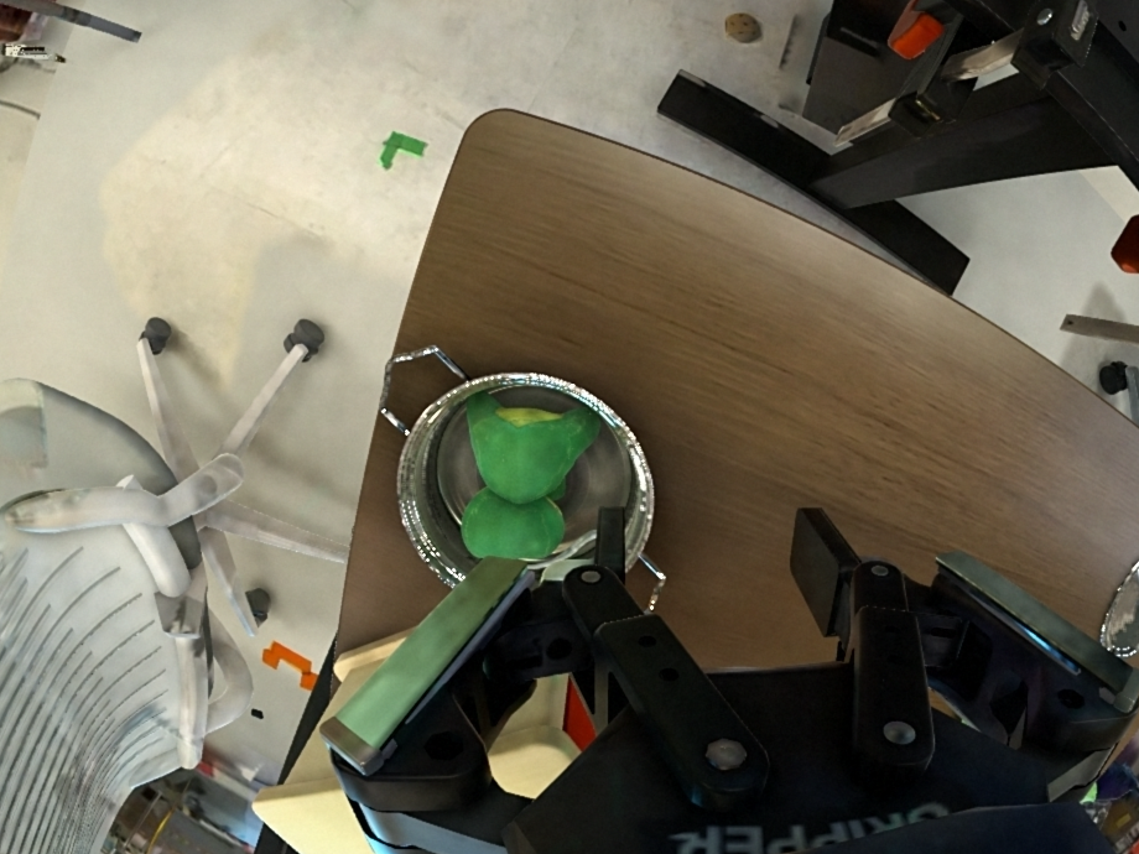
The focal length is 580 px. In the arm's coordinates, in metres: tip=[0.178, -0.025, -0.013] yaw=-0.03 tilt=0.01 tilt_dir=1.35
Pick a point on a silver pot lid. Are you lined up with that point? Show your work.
Silver pot lid: pixel (1124, 620)
Where the gripper would land: (683, 451)
Gap right in the picture: about 0.321 m
Gap up in the picture: about -0.118 m
Picture right, in the arm's axes = (cos(yaw), sin(yaw)) = (cos(-0.03), sin(-0.03)) = (1.000, -0.030)
Picture up, in the arm's axes = (-sin(yaw), cos(yaw)) = (0.030, 1.000)
Move = gap right * picture right + gap up * picture up = 0.321 * (1.000, -0.030) + (-0.118) * (0.030, 1.000) = (0.317, -0.128) m
Goal = tip + move = (0.178, -0.025) + (0.317, -0.128) = (0.495, -0.153) m
Distance to move = sqrt(0.317^2 + (-0.128)^2) = 0.342 m
Lined up (within 0.02 m)? 0.342 >= 0.02, so no
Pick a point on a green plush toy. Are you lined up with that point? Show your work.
Green plush toy: pixel (516, 464)
Where the gripper would land: (683, 451)
Gap right in the picture: about -0.064 m
Gap up in the picture: about 0.005 m, after correcting for the viewing angle (in raw pixels, the point is below the landing spot)
Picture right, in the arm's axes = (cos(yaw), sin(yaw)) = (cos(-0.03), sin(-0.03)) = (1.000, -0.030)
Picture up, in the arm's axes = (-sin(yaw), cos(yaw)) = (0.030, 1.000)
Move = gap right * picture right + gap up * picture up = -0.064 * (1.000, -0.030) + 0.005 * (0.030, 1.000) = (-0.064, 0.007) m
Goal = tip + move = (0.178, -0.025) + (-0.064, 0.007) = (0.114, -0.018) m
Distance to move = sqrt((-0.064)^2 + 0.007^2) = 0.064 m
Lined up (within 0.02 m)? 0.064 >= 0.02, so no
